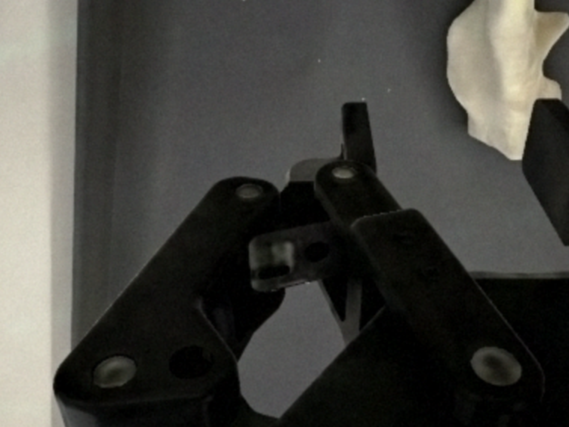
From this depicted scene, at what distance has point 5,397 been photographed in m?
0.362

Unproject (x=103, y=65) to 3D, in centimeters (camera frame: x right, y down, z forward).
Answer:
(-6.8, -5.5, 23.5)

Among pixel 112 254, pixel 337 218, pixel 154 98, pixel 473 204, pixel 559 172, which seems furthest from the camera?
pixel 112 254

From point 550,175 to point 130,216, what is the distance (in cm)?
19.2

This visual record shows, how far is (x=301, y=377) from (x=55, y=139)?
17.7 centimetres

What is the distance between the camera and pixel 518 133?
22.3 centimetres

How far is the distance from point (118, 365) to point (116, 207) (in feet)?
0.689

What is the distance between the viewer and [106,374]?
0.081 m

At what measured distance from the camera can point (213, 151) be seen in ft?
0.873

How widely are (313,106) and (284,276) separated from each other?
14.0cm

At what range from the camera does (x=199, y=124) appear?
25.9 centimetres

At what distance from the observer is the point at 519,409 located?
7.1 cm

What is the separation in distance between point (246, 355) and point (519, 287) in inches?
9.88

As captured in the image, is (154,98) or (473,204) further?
(473,204)

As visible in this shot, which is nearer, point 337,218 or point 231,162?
point 337,218

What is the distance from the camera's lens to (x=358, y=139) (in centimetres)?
14.1

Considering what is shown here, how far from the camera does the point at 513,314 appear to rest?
9.1 centimetres

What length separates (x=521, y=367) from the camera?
2.92 inches

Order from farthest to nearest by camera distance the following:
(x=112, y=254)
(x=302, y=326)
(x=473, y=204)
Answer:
(x=302, y=326), (x=112, y=254), (x=473, y=204)

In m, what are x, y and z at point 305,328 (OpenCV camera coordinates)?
(0.011, 0.059, 0.320)

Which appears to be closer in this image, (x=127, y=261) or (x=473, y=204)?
(x=473, y=204)

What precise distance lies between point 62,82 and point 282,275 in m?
0.171

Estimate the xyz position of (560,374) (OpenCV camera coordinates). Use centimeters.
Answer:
(3.6, 2.1, 8.1)
